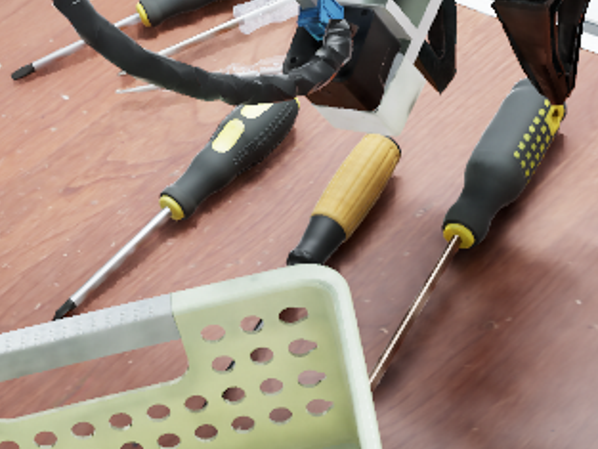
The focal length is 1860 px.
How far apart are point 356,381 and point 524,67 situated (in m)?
0.173

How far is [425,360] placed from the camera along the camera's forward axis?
0.758 meters

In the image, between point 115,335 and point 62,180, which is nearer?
point 115,335

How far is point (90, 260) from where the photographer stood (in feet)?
2.804

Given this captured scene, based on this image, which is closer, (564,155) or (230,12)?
(564,155)

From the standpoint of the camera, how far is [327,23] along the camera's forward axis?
64.7 cm

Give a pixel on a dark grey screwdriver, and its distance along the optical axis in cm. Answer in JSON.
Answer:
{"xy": [520, 117], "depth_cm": 81.6}

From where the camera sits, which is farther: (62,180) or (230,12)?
(230,12)

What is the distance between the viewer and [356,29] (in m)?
0.648

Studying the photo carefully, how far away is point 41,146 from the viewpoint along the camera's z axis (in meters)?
0.931

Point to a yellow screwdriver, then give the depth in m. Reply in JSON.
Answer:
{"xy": [329, 220], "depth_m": 0.811}

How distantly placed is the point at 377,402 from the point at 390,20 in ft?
0.538

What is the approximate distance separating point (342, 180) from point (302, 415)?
5.50 inches

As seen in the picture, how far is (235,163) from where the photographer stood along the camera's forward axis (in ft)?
2.830

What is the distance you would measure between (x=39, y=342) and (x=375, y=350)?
0.491 feet

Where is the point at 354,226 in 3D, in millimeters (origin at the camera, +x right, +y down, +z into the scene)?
(24, 1, 818)

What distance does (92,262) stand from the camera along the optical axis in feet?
2.800

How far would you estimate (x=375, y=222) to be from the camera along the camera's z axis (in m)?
0.830

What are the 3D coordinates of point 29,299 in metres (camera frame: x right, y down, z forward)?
(-0.121, 0.033, 0.844)
